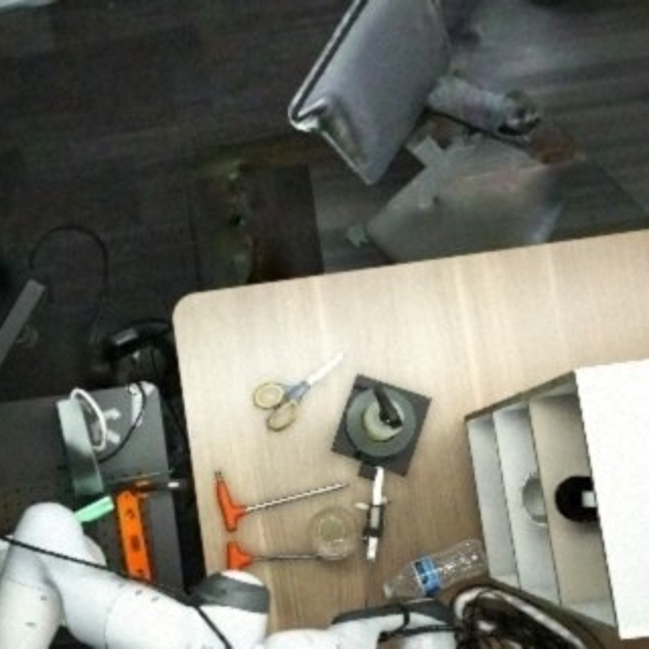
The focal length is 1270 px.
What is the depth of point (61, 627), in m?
2.357
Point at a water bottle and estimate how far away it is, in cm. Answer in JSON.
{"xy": [433, 572], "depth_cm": 230.2}
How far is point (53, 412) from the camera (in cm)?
242.2
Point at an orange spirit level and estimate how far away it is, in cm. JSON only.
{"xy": [136, 536], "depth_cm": 234.2}
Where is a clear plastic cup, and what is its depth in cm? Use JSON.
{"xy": [339, 526], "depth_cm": 238.4}
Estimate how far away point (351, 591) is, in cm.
237.0
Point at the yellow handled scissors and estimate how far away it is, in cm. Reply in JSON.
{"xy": [295, 394], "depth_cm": 241.3}
